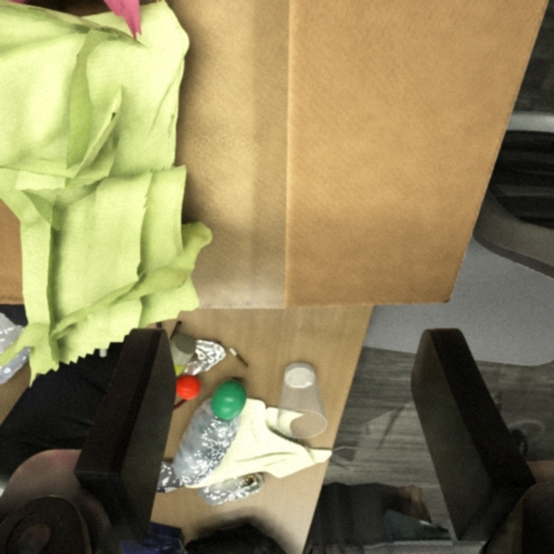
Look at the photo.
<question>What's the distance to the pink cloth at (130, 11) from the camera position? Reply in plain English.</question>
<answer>Depth: 7 in.</answer>
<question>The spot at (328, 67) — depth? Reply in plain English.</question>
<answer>About 9 in from the camera.</answer>
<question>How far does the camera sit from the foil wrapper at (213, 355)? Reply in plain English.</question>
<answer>It's 29 in away.</answer>
